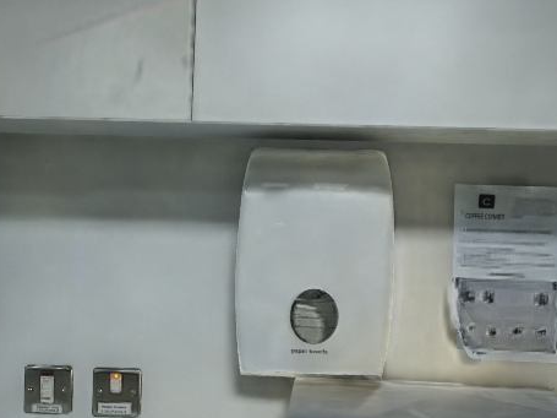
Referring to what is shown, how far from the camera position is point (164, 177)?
3.588 feet

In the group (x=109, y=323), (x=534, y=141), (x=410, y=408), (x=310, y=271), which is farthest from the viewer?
(x=109, y=323)

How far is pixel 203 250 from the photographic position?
1085 mm

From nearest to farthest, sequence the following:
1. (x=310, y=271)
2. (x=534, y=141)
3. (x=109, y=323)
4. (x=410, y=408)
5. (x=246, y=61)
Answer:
(x=246, y=61), (x=410, y=408), (x=310, y=271), (x=534, y=141), (x=109, y=323)

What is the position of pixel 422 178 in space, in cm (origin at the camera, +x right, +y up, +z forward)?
(24.9, 5.3, 106.9)

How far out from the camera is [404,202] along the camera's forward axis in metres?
1.07

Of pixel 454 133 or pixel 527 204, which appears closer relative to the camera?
pixel 454 133

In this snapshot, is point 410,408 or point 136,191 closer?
point 410,408

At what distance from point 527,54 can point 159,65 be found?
469 mm

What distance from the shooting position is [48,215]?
1102mm

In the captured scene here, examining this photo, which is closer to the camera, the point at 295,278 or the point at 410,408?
the point at 410,408

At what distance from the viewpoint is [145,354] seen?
3.556 ft

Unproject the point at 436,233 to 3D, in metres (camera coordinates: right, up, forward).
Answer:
(0.271, -0.042, 1.064)

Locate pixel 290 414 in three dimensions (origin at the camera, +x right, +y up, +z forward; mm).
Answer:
(16, -276, 829)

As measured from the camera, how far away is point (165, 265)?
3.569 ft

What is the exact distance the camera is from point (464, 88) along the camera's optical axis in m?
0.79

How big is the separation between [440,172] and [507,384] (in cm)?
37.7

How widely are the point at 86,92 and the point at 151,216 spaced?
0.32 m

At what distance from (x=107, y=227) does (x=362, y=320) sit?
47.8 cm

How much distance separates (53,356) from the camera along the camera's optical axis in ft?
3.58

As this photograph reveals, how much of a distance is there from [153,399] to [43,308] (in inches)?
9.92

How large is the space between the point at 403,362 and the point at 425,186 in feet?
0.99

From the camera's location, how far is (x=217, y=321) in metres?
1.08
